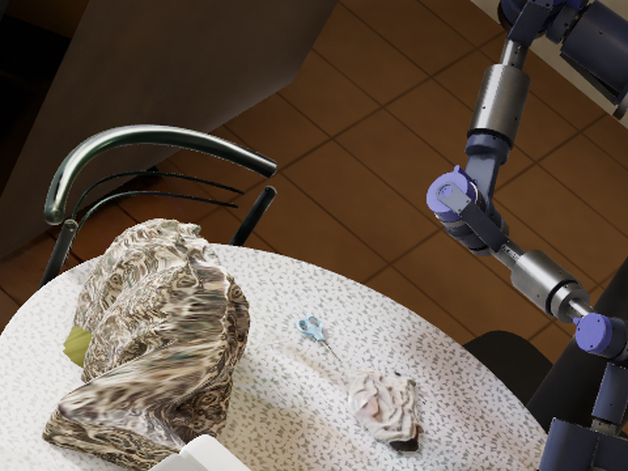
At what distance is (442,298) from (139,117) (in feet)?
2.63

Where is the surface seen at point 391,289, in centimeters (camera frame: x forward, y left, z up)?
(612.3, -16.0, -11.2)

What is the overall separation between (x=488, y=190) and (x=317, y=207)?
1528 millimetres

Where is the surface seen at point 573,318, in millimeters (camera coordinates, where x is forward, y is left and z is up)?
(4502, -393, -126)

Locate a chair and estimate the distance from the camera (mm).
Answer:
[240,153], 4864 mm

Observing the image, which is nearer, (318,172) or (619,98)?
(619,98)

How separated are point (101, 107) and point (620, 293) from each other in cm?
117.3

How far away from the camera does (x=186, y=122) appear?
6063mm

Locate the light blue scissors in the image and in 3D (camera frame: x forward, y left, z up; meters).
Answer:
[315,332], at (4.759, -0.003, -0.156)

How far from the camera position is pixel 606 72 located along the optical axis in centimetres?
478.1

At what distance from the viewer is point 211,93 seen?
6063mm

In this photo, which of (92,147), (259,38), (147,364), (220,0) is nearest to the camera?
(147,364)

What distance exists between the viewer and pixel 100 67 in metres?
5.41

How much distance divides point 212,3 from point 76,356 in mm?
1345

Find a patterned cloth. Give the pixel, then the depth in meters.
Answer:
[166, 278], 4.375 meters

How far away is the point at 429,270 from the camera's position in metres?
6.22

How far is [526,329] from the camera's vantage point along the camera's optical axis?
6.21 metres

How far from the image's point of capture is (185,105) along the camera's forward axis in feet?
19.61

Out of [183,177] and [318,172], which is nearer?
[183,177]

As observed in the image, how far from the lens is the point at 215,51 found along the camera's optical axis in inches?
231.98
